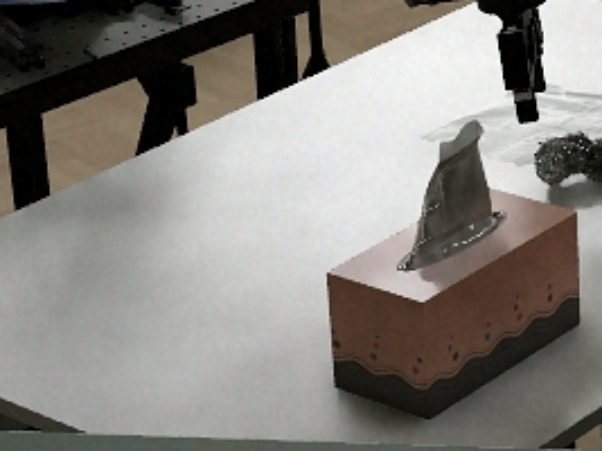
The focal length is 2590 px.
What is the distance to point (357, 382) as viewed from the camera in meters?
2.417

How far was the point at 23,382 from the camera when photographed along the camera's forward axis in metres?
2.499

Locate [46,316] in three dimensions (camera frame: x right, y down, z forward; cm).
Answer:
(-25.7, 9.2, 262.7)

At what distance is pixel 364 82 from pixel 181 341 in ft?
2.301

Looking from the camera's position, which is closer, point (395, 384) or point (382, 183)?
point (395, 384)

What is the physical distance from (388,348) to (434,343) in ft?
0.155

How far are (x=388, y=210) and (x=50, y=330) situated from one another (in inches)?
16.55

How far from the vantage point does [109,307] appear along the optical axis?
263.6 centimetres

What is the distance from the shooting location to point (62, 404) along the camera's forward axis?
2.451 m

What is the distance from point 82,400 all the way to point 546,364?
1.446 ft

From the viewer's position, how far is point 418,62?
321.4cm

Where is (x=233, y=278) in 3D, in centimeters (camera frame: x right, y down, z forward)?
(-7.0, 5.5, 267.8)

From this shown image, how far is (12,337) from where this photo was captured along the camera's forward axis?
2.590 meters

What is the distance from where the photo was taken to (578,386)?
94.83 inches

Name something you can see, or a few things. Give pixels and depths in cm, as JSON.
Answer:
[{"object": "orange tissue box", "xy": [485, 316], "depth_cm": 240.0}]

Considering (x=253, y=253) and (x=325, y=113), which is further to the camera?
(x=325, y=113)

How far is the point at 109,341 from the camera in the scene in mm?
2565
